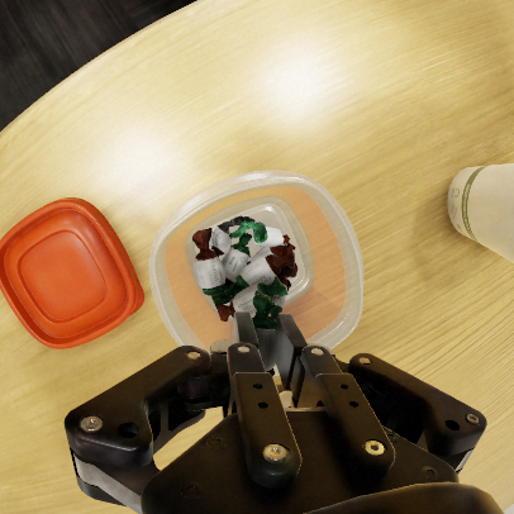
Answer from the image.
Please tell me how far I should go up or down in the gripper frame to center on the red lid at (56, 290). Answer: You'd move 0.4 inches down.
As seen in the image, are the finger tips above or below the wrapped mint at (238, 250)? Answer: In the image, the finger tips are below the wrapped mint at (238, 250).
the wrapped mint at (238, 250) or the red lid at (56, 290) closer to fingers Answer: Closer one's the wrapped mint.
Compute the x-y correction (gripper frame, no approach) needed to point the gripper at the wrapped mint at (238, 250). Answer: It's 0.2 inches left and 0.9 inches up.
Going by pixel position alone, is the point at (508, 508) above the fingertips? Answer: No.
